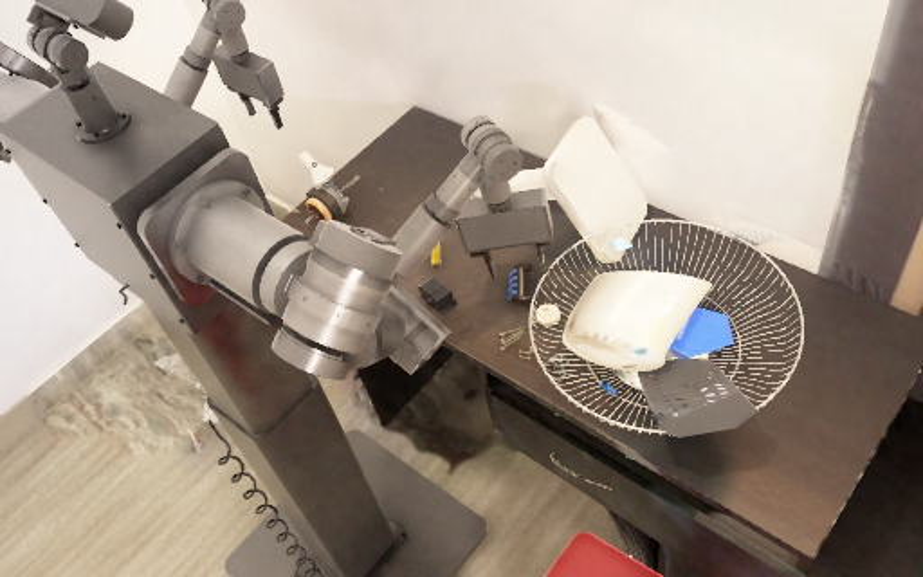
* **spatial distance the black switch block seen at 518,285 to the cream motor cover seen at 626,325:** 0.25 m
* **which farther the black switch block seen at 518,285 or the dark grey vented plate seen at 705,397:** The black switch block
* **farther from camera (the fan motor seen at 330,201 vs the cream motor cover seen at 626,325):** The fan motor
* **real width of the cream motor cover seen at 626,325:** 0.17 m
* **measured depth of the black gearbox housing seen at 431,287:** 1.52 m
